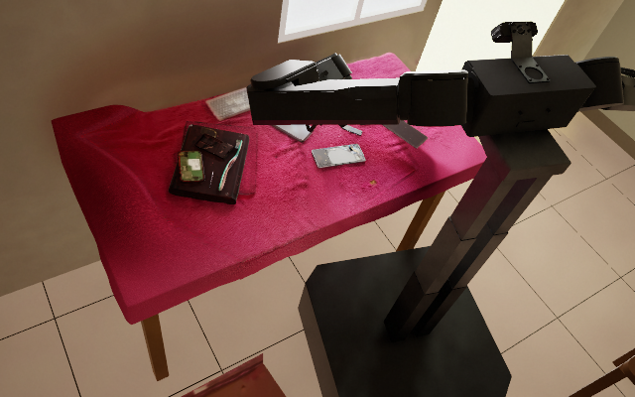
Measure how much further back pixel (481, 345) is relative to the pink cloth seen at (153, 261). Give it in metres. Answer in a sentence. The depth gap between the pink cloth seen at (153, 261) and the farther pixel (481, 345) is 0.55 metres.
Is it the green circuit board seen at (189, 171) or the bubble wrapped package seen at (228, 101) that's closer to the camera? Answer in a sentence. Of the green circuit board seen at (189, 171) and the bubble wrapped package seen at (228, 101), the one in front from the camera's view is the green circuit board.
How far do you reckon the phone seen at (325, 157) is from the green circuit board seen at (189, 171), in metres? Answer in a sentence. The segment joining the phone seen at (325, 157) and the green circuit board seen at (189, 171) has a length of 0.41 metres.
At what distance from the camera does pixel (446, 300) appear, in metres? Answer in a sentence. The scene depth at pixel (446, 300) is 1.61 metres.
